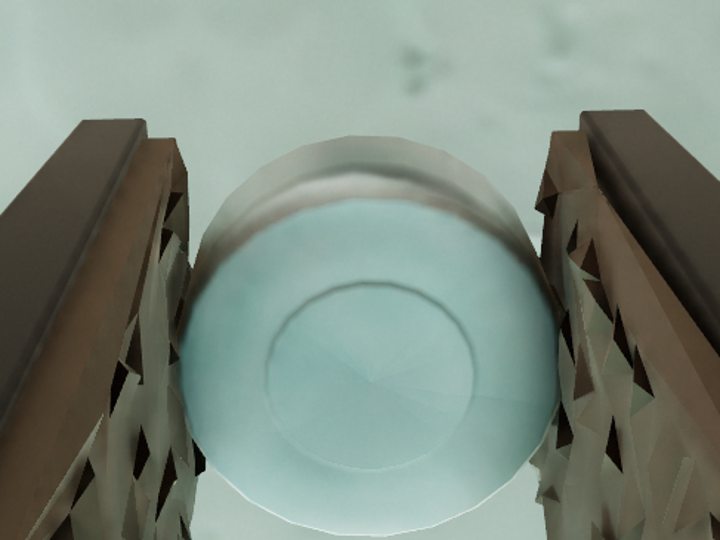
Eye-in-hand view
1. Depth to the round cap seen at column 367, row 290, please. (in centimetres)
6.9 centimetres
2. How far are the spot at pixel column 423, row 351 and the spot at pixel column 391, row 302 from each other, in centimetres?
0.4 centimetres
3. depth from camera for the spot at pixel column 444, row 213
(in centimetres)
6.8 centimetres
